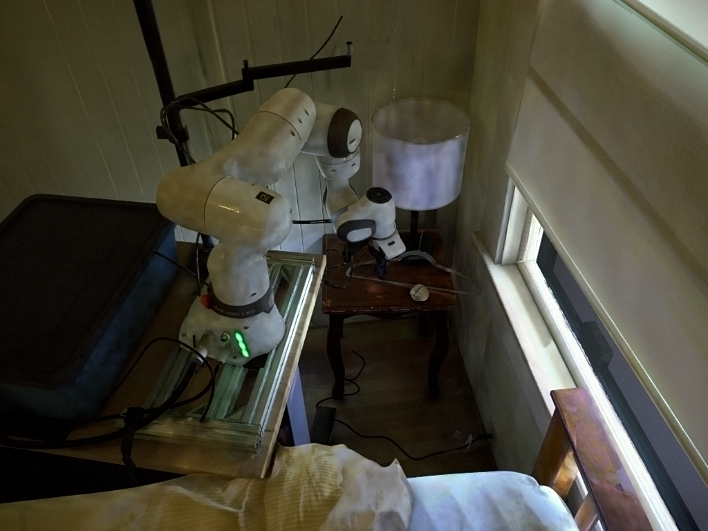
What's the depth of the clothes hanger @ (419, 251) in this frame?
A. 1.83 m
B. 1.19 m
Answer: A
Which one is more in the foreground, pixel (56, 245) or the bedside table @ (337, 301)?
A. pixel (56, 245)
B. the bedside table @ (337, 301)
Answer: A
What is the distance between the camera and the table lamp @ (401, 126)?
A. 5.07 m
B. 1.70 m
C. 2.94 m
Answer: B
Which is closer to where the photo was taken from, pixel (220, 296) or pixel (422, 245)?
A. pixel (422, 245)
B. pixel (220, 296)
Answer: B
